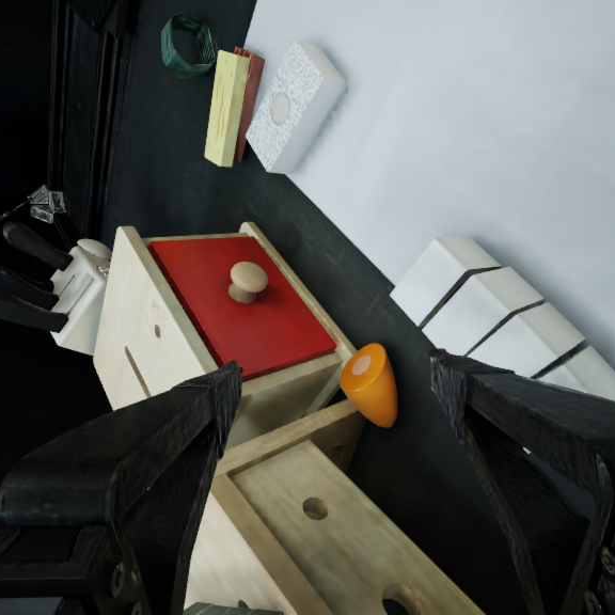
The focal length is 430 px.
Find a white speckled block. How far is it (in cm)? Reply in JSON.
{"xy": [298, 117], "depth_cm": 25.8}
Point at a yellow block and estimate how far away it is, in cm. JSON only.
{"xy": [224, 112], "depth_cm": 31.0}
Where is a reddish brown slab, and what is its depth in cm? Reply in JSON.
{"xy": [253, 89], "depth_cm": 30.8}
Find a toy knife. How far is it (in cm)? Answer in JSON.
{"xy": [19, 235], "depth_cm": 33.3}
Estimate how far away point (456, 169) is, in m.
0.213
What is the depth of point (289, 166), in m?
0.290
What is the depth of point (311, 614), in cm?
16.1
